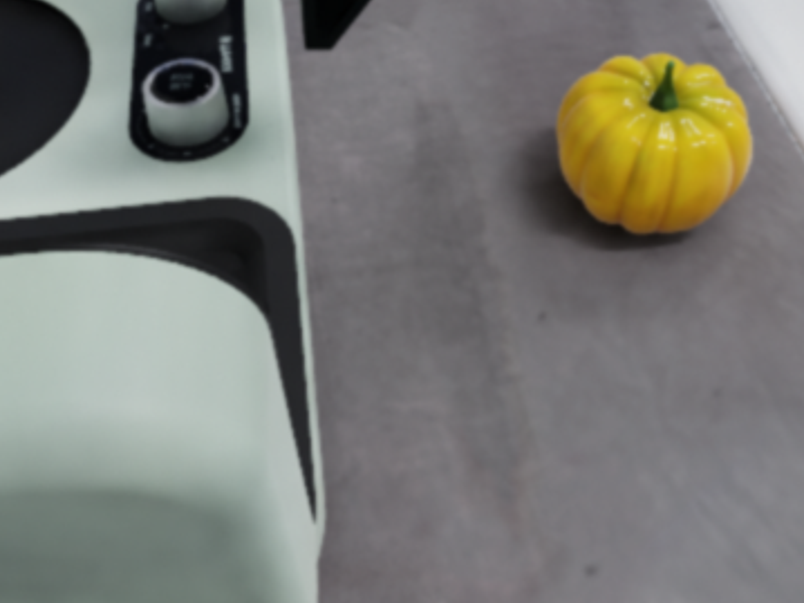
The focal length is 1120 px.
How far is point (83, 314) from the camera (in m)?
0.16
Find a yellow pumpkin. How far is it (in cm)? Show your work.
Pixel: (623, 122)
Endpoints: (557, 143), (752, 143)
Apparent size = 752 - 557 = 195 px
Physical size ≈ 7.9 cm
Depth = focal length · physical size / apparent size = 1120 · 7.9 / 195 = 45.4 cm
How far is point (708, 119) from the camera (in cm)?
46.2
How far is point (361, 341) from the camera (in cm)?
45.9
